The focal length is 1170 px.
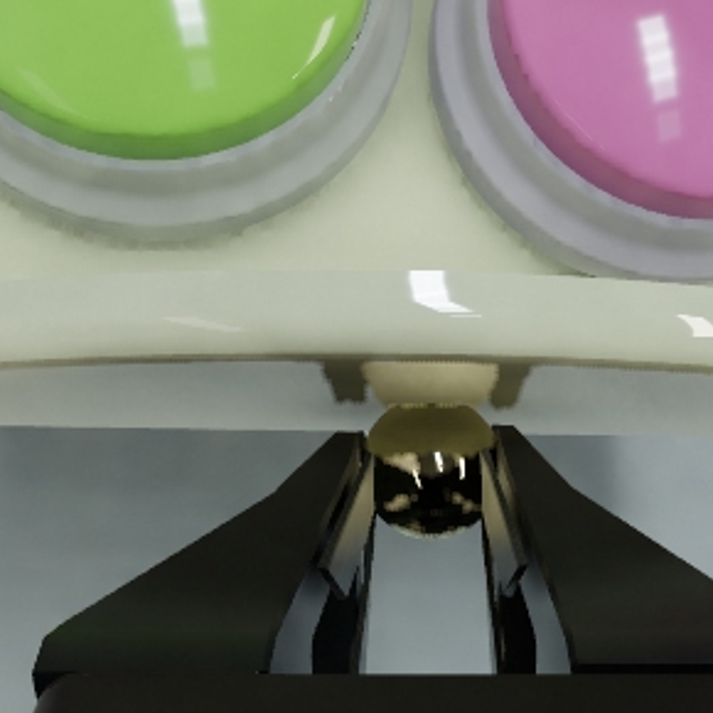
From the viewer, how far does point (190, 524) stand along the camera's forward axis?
37.1 cm

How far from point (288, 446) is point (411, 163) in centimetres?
18.5

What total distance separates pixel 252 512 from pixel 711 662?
58 millimetres

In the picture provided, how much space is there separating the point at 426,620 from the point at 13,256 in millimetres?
214

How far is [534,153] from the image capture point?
18.8 centimetres

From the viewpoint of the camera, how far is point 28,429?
372 millimetres

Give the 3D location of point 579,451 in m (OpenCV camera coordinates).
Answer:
(0.073, 0.031, 0.384)

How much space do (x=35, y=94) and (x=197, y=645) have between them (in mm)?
98

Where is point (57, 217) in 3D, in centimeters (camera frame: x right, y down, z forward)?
(-4.9, -2.3, 19.6)

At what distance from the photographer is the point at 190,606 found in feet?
0.37

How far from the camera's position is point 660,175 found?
0.585ft

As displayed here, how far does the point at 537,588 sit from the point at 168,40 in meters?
0.10

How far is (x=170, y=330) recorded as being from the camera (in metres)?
0.13

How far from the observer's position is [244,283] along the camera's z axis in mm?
131

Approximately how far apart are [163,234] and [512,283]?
83 mm

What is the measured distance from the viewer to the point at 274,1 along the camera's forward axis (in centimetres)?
17.5

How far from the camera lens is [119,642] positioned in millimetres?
106

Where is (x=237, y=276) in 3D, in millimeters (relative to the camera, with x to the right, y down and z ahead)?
(-13, -9, 131)
